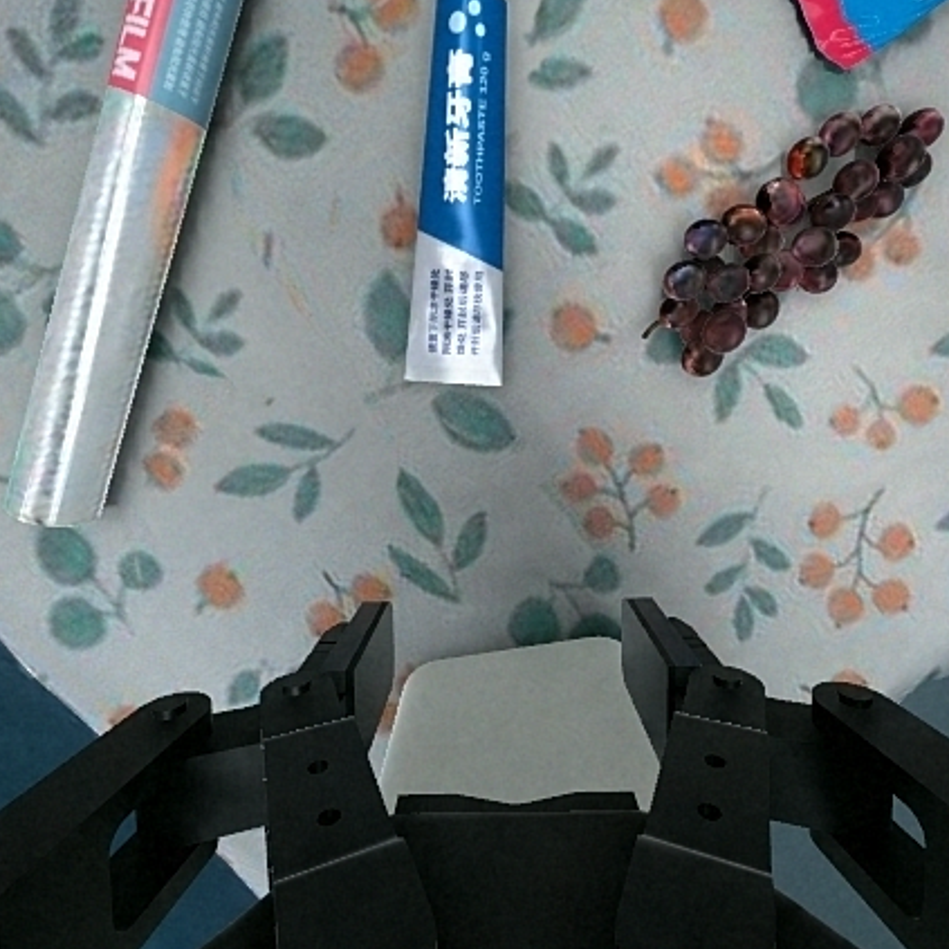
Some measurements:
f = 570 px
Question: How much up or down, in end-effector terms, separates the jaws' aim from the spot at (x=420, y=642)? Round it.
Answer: down 0.08 m

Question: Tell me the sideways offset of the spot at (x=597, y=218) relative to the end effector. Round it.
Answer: right 0.05 m

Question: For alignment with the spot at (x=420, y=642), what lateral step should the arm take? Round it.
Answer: left 0.05 m

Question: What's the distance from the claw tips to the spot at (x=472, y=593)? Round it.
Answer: about 0.18 m

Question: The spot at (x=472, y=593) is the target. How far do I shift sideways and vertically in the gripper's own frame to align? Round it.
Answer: left 0.02 m; down 0.05 m

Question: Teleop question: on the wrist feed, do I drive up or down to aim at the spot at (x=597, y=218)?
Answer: up

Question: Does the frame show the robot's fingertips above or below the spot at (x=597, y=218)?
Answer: below

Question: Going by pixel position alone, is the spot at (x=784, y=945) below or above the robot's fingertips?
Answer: below

